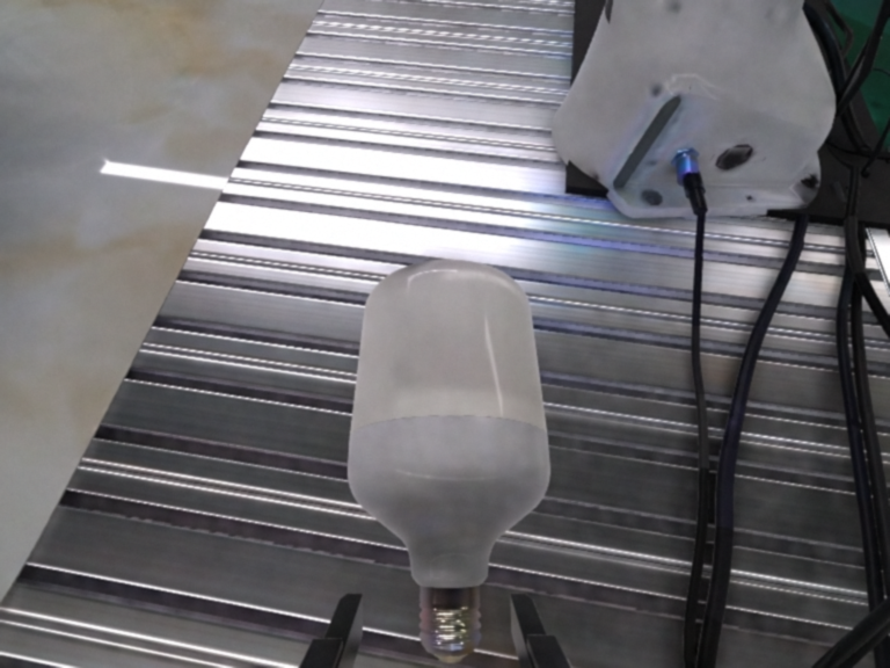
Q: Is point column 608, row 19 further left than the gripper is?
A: No.
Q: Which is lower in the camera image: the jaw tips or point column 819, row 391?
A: The jaw tips.
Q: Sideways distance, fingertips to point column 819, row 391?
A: Right: 0.252 meters.
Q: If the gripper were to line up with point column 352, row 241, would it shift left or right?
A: Left.
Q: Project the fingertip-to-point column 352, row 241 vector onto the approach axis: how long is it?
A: Approximately 0.120 meters.
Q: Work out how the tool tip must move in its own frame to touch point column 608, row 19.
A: Right: 0.116 meters; up: 0.347 meters; forward: 0.058 meters.
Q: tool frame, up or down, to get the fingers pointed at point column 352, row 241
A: Up.
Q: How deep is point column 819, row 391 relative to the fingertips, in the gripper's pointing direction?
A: Approximately 0.079 meters.
